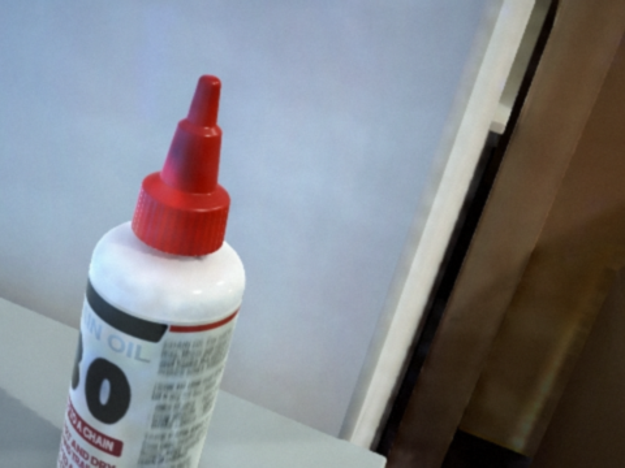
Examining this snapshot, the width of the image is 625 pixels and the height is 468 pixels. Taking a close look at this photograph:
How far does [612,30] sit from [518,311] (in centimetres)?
31.2

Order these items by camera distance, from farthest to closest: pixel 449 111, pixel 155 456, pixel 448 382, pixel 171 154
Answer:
pixel 448 382, pixel 449 111, pixel 155 456, pixel 171 154

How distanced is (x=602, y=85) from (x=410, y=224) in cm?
61.8

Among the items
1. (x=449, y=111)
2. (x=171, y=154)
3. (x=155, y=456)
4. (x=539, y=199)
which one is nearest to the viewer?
(x=171, y=154)

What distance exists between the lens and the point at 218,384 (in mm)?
233

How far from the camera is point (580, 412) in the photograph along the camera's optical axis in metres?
0.769

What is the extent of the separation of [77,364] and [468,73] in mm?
148

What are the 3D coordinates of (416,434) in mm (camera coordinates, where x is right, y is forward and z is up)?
(124, 1034, -242)

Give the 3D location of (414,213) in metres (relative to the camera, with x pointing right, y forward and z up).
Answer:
(0.035, 0.292, 0.007)

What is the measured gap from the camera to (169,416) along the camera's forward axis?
22.3 cm

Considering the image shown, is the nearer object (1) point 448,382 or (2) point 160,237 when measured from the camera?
(2) point 160,237

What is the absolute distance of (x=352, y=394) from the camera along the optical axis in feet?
1.065

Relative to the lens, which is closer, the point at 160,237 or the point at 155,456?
the point at 160,237

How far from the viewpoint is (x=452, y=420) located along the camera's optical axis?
101.3cm

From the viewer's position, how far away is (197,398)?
225 millimetres

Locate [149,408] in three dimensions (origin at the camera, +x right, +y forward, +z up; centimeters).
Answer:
(-4.2, 21.9, -4.5)

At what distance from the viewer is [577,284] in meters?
0.919

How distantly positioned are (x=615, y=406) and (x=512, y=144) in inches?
12.18

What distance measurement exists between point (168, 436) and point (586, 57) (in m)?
0.710

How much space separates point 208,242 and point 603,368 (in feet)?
1.988

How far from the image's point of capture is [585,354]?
2.716 ft

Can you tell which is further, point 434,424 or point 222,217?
point 434,424

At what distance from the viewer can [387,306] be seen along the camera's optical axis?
0.307 m
